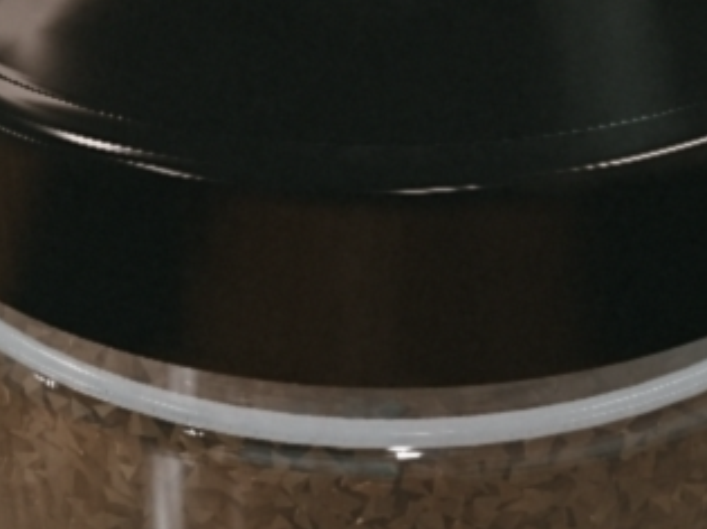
1. Along the viewing direction, how far away is the spot at (x=674, y=243)? Report lengths in mm. Use a full sentence.
The spot at (x=674, y=243) sits 83 millimeters from the camera.
2. What distance separates the spot at (x=5, y=23) from the camera? Report lengths in mm. Use a full sentence.
The spot at (x=5, y=23) has a depth from the camera of 91 millimeters.
3. Could you work out the distance between the spot at (x=12, y=137) and the spot at (x=674, y=243)? Report lengths in mm. Use a full sentence.
The spot at (x=674, y=243) lies at a distance from the spot at (x=12, y=137) of about 38 millimeters.
